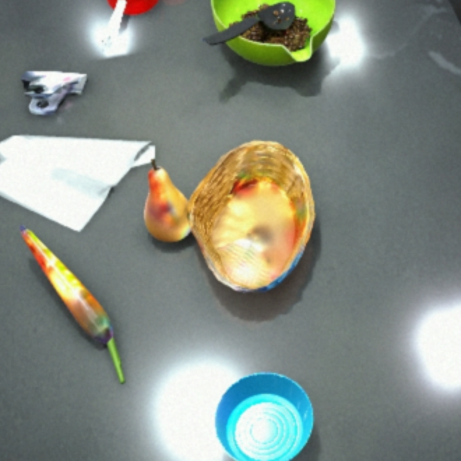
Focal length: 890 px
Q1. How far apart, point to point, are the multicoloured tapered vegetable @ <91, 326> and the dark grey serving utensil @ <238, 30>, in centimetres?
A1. 48 centimetres

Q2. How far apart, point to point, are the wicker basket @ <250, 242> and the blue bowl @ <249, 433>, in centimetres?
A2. 27 centimetres

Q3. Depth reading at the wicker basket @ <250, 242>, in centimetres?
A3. 123 centimetres

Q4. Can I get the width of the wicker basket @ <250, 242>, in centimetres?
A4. 17 centimetres

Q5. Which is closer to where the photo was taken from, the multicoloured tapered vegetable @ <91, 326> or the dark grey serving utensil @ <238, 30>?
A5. the multicoloured tapered vegetable

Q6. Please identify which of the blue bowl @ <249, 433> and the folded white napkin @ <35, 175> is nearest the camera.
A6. the blue bowl

